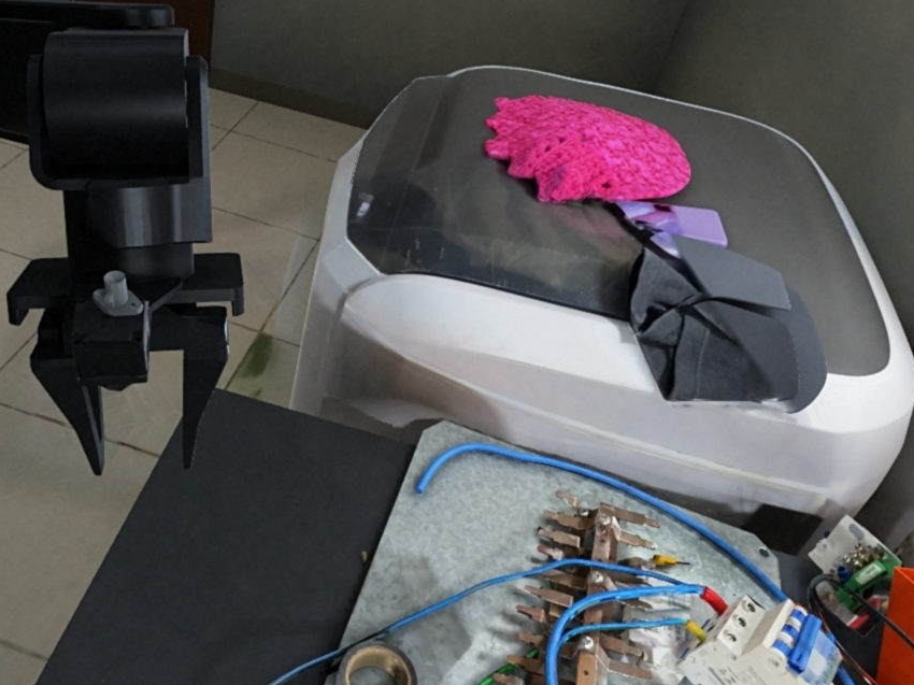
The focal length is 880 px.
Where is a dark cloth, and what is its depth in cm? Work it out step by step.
Position in the image: (695, 312)
Endpoints: (629, 313), (817, 332)
Size in the image = √((817 − 629)² + (332 − 313)²) = 189 px
Actual size ≈ 16.4 cm
Distance from the camera = focal length × actual size ÷ size in the image = 880 × 16.4 ÷ 189 = 76.4 cm
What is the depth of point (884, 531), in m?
0.887
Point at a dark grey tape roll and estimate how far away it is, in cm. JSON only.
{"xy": [391, 654], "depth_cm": 57.6}
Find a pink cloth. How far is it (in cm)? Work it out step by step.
Position in the image: (591, 140)
Endpoints: (485, 143), (685, 160)
Size in the image = √((685 − 485)² + (160 − 143)²) = 201 px
Actual size ≈ 22.0 cm
Distance from the camera = focal length × actual size ÷ size in the image = 880 × 22.0 ÷ 201 = 96.3 cm
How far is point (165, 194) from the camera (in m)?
0.378
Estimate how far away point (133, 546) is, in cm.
63.9
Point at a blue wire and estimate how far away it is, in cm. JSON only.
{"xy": [643, 496], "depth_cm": 74.6}
